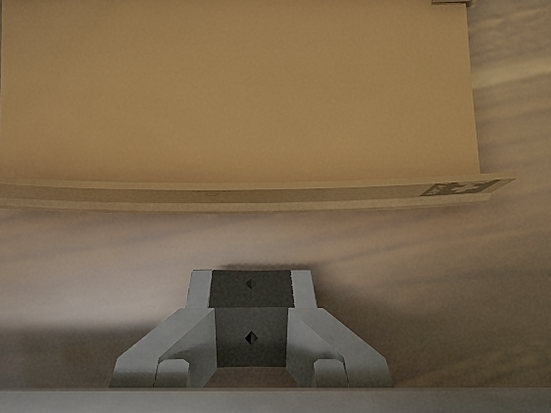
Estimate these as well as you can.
Along the camera's viewing axis, the point at column 122, row 83 is sixteen centimetres out.
Seen from the camera, the point at column 271, row 180 lies at a depth of fifteen centimetres.
The scene depth at the point at column 315, row 277 is sixteen centimetres.
From where the picture was taken, the point at column 238, row 235 is about sixteen centimetres away.
The vector from the point at column 490, row 225 to the point at column 315, row 277 has a length of five centimetres.
